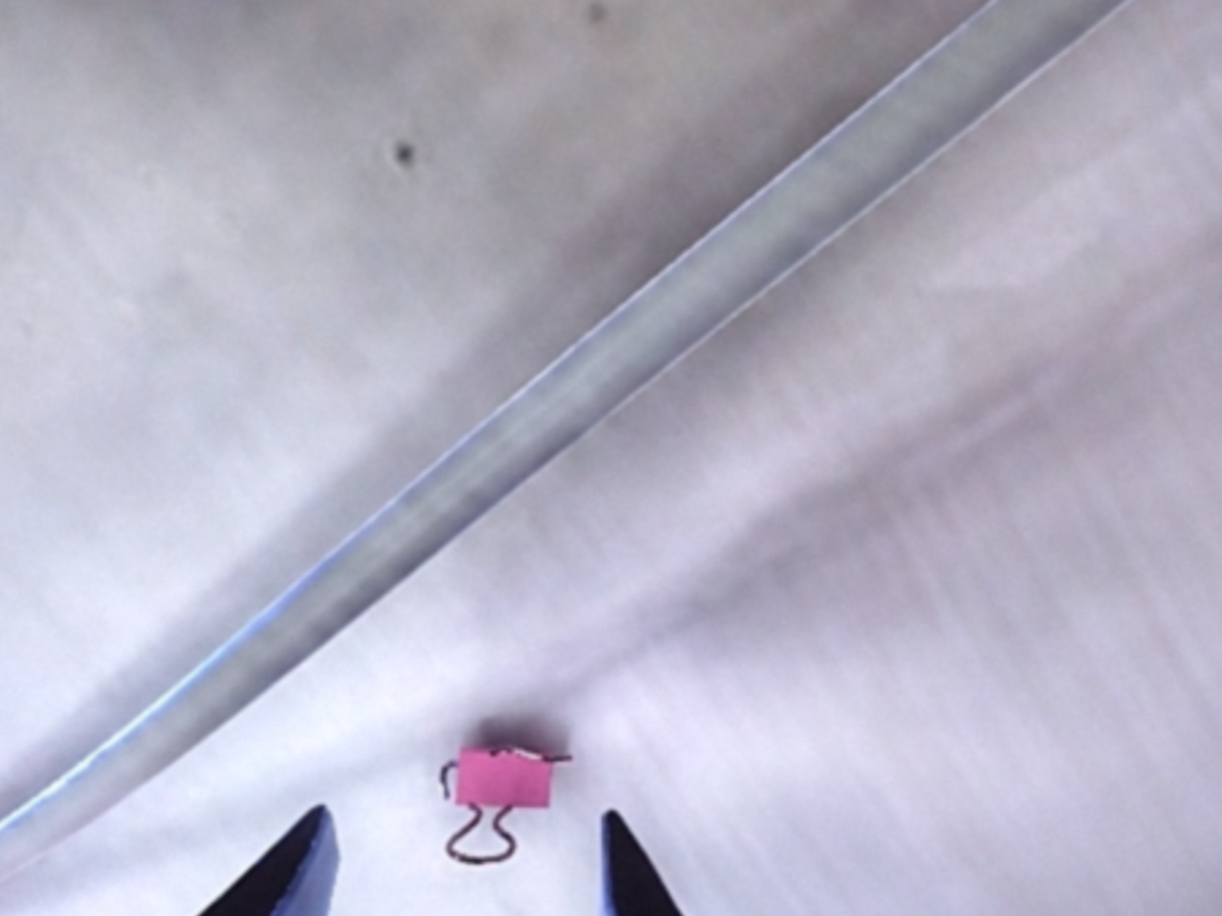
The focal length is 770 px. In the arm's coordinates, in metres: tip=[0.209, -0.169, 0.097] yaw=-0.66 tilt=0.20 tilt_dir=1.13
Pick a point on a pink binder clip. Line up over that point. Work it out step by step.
Pink binder clip: at (518, 773)
Spot straight below the gripper: (491, 755)
Gap right in the picture ≈ 0.005 m
Gap up in the picture ≈ -0.003 m
Picture right, in the arm's axes = (cos(yaw), sin(yaw)) = (cos(-0.66), sin(-0.66)) = (0.790, -0.613)
Picture up, in the arm's axes = (-sin(yaw), cos(yaw)) = (0.613, 0.790)
Move = gap right · picture right + gap up · picture up = 0.005 · (0.790, -0.613) + (-0.003) · (0.613, 0.790) = (0.002, -0.005) m
New position = tip + move = (0.209, -0.169) + (0.002, -0.005) = (0.211, -0.174) m
Distance to move = √(0.002² + (-0.005)²) = 0.005 m
Lined up before moving (within 0.02 m)? 0.005 < 0.02, so yes
